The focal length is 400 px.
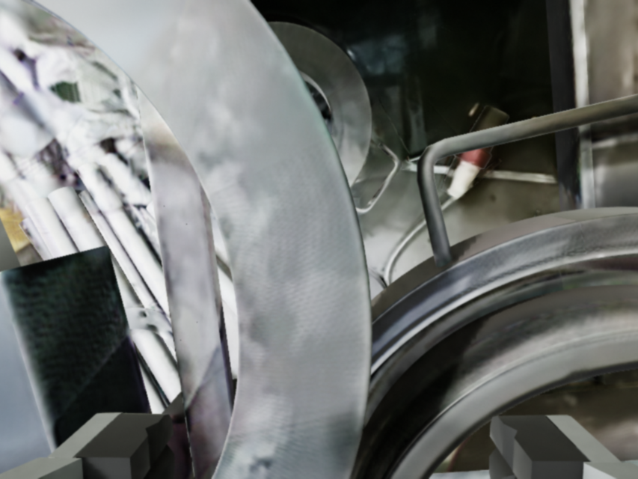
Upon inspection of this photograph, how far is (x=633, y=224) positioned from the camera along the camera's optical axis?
153 mm

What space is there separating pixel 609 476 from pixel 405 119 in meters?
0.932

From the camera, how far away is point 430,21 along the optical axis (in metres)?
0.887

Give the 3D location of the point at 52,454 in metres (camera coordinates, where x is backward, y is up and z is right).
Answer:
(-0.069, -0.037, -0.046)

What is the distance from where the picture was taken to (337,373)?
0.425 feet

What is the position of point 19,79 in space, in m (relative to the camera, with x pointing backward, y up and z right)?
(-1.017, 0.404, -0.756)

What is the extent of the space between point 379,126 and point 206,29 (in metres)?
0.857

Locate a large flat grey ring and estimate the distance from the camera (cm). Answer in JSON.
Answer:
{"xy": [283, 257], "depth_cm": 12.7}

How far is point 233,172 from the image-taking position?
12.5cm

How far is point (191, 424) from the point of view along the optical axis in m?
0.217

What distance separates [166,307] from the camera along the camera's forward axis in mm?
1008

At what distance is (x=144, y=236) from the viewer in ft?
3.428

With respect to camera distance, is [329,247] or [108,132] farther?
[108,132]

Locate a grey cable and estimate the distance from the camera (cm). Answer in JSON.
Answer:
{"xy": [404, 239], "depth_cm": 96.1}

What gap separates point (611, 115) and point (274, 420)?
0.181m

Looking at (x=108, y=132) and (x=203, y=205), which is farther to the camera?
(x=108, y=132)

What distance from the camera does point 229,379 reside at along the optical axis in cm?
21.4

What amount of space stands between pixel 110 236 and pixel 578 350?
106.0 centimetres

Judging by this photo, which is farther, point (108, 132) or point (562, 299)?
point (108, 132)
